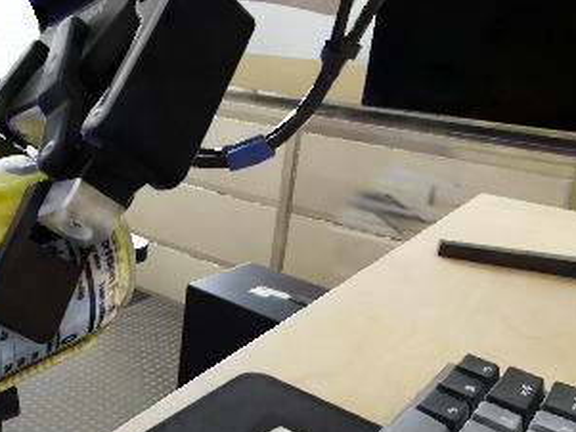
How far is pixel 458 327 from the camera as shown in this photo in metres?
0.41

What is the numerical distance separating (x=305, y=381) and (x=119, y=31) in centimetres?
20.5

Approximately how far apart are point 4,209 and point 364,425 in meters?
0.19

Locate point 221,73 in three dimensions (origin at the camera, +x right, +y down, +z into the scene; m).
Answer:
(-0.018, -0.039, 0.163)

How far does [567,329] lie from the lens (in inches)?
17.32

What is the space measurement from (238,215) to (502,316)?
1575 mm

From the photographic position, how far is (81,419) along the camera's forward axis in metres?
1.47

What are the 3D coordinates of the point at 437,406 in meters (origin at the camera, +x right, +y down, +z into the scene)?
(0.059, 0.076, 0.253)

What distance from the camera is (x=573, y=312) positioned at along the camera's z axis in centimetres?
47.5

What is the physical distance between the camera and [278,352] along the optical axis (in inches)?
13.44

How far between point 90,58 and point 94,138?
49 mm

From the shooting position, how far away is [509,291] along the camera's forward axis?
502 mm

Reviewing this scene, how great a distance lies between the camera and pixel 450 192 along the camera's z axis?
1642 millimetres

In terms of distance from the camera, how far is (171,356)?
184.7cm

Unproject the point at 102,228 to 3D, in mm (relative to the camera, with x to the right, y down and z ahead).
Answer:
(-48, 3, 151)

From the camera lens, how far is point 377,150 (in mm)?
1720
